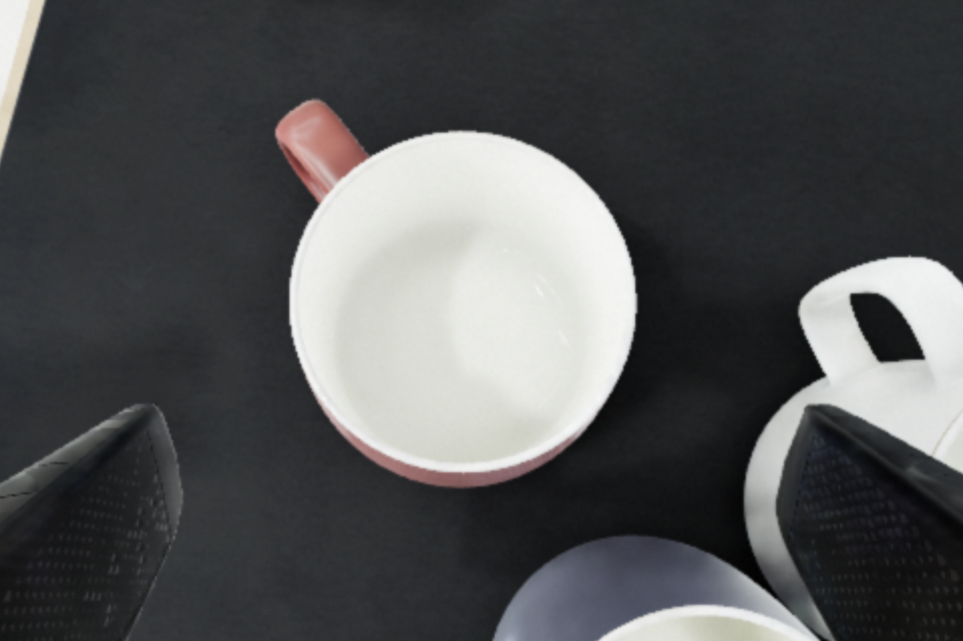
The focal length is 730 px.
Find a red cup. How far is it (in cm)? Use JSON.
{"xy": [479, 308], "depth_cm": 25.1}
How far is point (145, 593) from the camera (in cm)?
11.0
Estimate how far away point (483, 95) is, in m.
0.265
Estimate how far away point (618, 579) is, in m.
0.181
